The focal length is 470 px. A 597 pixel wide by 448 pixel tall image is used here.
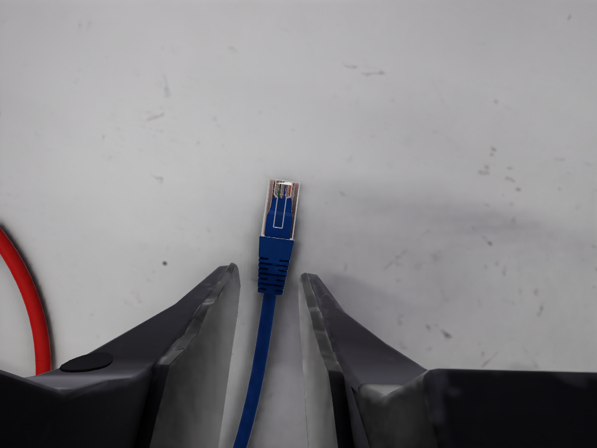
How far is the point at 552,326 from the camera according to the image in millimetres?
185

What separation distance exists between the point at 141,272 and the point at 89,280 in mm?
21

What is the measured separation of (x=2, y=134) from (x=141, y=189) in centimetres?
5.7

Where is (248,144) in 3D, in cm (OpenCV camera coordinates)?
(-1.9, -3.1, 18.0)

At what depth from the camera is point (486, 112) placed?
0.181 meters

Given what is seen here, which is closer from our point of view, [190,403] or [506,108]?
[190,403]

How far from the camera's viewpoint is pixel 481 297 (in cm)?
18.4

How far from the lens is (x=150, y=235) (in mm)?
180

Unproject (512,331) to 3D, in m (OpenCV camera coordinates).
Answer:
(0.085, 0.043, 0.185)

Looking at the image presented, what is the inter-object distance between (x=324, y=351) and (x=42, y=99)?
154 millimetres

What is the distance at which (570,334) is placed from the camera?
185 mm

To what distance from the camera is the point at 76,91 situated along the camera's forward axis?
0.178 metres

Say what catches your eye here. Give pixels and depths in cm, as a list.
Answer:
- red ethernet cable [20, 270]: 17.4 cm
- blue ethernet cable [259, 349]: 17.6 cm

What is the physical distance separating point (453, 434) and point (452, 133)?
0.164 meters

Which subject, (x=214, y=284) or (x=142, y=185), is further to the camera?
(x=142, y=185)

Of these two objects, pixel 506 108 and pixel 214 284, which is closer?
pixel 214 284

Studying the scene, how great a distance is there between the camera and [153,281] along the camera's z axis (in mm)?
181

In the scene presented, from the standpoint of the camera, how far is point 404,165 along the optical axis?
0.181 metres
